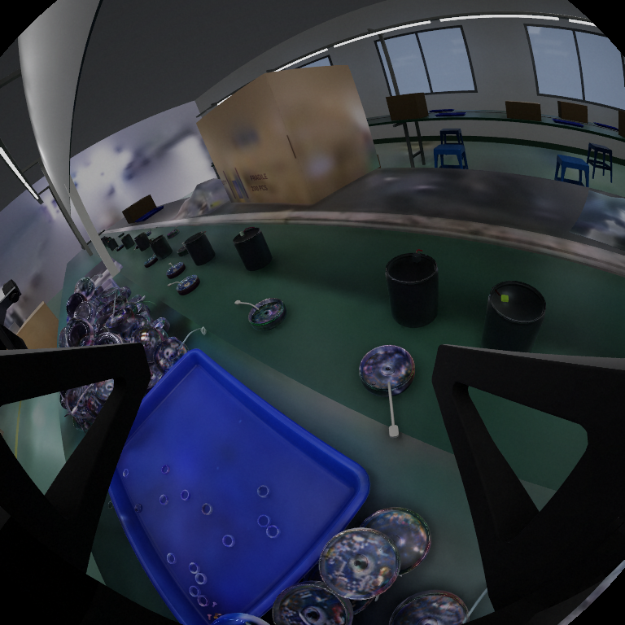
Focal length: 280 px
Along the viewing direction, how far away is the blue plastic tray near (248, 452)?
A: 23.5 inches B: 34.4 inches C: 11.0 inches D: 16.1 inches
C
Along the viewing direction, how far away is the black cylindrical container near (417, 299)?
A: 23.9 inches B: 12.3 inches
B
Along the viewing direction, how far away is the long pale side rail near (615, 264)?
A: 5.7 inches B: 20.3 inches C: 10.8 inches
C
